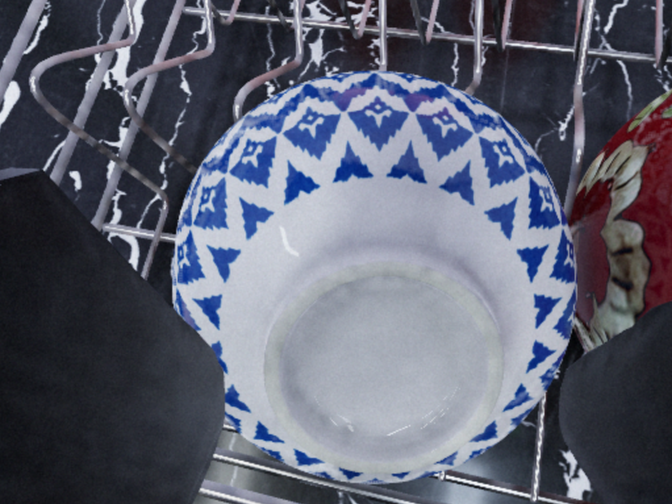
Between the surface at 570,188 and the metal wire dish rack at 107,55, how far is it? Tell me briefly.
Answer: approx 6.9 inches
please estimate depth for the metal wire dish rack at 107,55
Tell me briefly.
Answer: 8.1 inches or so.
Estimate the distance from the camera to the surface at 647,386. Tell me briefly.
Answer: 2.6 inches or so.
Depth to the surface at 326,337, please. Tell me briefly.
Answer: Depth: 4.4 inches.
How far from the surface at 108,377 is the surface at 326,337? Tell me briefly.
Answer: They're about 2.5 inches apart.
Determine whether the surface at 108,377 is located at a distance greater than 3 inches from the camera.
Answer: no
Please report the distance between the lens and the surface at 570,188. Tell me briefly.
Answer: 5.3 inches from the camera.
